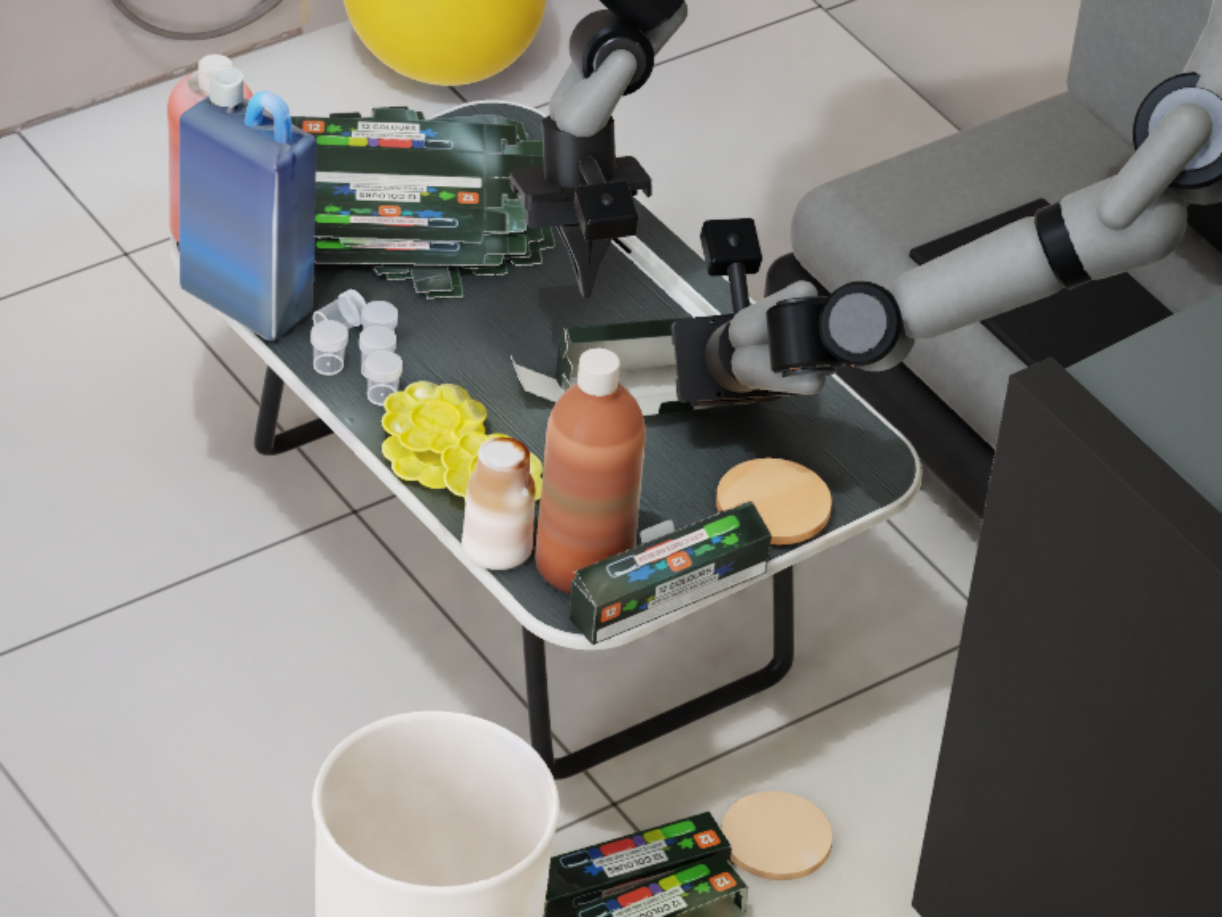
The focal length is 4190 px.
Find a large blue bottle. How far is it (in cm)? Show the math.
Pixel: (236, 209)
Endpoints: (180, 215), (314, 215)
Size in the image = 314 - 180 = 134 px
Physical size ≈ 11.4 cm
Distance from the camera = focal length · physical size / size in the image = 4190 · 11.4 / 134 = 356.5 cm
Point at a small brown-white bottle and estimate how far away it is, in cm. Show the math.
Pixel: (505, 548)
Endpoints: (466, 501), (534, 505)
Size in the image = √((534 - 466)² + (505 - 501)²) = 68 px
Physical size ≈ 5.2 cm
Distance from the camera = focal length · physical size / size in the image = 4190 · 5.2 / 68 = 320.4 cm
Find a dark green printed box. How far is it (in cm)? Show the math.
Pixel: (610, 583)
Endpoints: (569, 607), (766, 525)
Size in the image = √((766 - 569)² + (607 - 525)²) = 213 px
Physical size ≈ 16.8 cm
Distance from the camera = focal length · physical size / size in the image = 4190 · 16.8 / 213 = 330.5 cm
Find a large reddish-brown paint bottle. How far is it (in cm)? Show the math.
Pixel: (600, 441)
Endpoints: (542, 483), (639, 492)
Size in the image = √((639 - 542)² + (492 - 483)²) = 97 px
Physical size ≈ 7.3 cm
Distance from the camera = focal length · physical size / size in the image = 4190 · 7.3 / 97 = 315.3 cm
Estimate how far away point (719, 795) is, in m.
3.403
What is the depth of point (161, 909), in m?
3.271
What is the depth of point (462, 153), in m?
3.561
